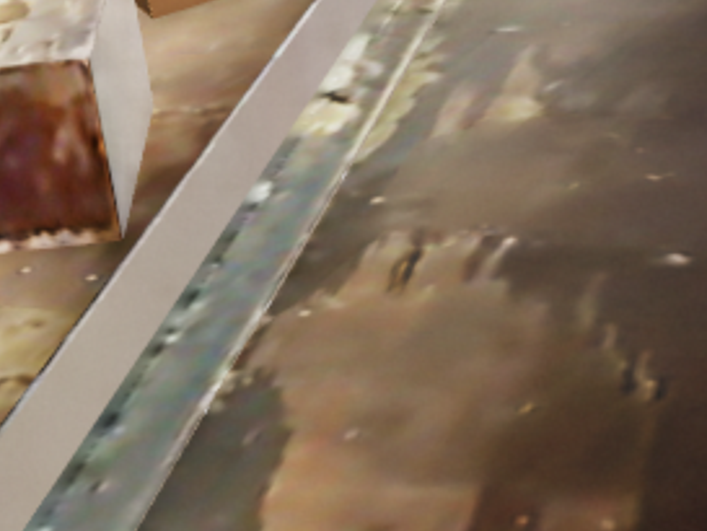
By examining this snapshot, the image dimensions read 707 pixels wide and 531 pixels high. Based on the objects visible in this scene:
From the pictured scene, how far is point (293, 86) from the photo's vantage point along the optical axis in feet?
2.249

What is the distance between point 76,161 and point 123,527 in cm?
17.4

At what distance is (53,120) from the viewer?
60.3 cm

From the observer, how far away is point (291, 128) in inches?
26.86

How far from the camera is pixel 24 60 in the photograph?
598 millimetres

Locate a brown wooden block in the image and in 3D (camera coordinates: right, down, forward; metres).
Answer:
(45,115), at (-0.105, -0.051, 0.602)

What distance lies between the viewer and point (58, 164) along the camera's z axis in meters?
0.610

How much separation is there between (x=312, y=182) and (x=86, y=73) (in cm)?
9.4

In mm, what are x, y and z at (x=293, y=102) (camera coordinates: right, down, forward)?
(-23, -63, 685)

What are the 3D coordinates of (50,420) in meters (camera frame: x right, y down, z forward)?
(-0.085, 0.043, 0.495)

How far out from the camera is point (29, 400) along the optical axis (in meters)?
0.483

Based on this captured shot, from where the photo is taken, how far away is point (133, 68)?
684 mm

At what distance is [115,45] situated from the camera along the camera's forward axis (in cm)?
64.8
